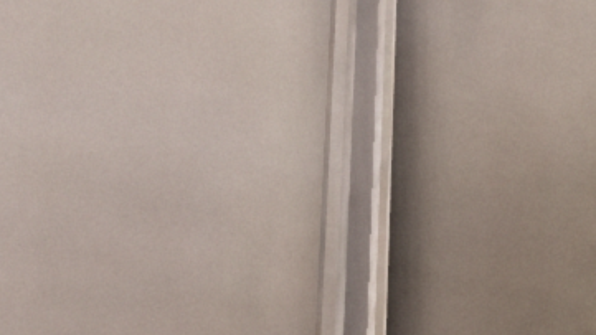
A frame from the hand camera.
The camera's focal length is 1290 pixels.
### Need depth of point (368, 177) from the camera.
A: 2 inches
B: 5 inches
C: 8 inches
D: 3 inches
B

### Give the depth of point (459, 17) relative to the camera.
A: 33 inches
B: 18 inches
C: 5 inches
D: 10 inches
C

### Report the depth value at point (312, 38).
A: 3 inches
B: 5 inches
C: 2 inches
B

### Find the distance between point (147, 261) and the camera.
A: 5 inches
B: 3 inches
A

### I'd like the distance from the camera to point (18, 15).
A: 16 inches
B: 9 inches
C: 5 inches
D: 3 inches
C

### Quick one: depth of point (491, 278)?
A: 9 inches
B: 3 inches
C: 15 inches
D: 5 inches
D

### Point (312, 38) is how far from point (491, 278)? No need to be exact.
1 inch.

